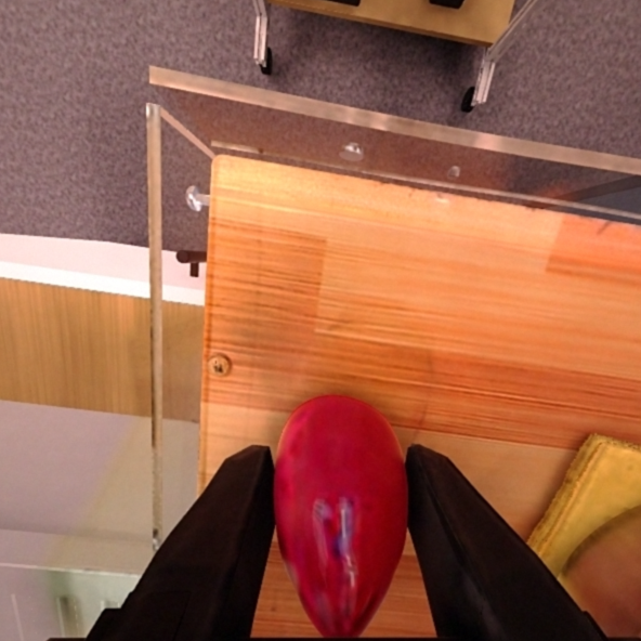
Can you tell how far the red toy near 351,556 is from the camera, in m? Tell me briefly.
It's 0.053 m away.
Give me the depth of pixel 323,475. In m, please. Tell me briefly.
It's about 0.060 m away.
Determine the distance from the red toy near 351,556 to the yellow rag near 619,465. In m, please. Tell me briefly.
About 0.104 m.
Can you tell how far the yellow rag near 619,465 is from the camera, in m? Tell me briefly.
About 0.088 m.
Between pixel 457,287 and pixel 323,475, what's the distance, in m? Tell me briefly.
About 0.068 m.
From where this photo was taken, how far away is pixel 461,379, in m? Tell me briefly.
Approximately 0.090 m.
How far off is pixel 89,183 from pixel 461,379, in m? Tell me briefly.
Around 0.869 m, point to point.
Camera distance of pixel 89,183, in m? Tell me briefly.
0.630 m from the camera.
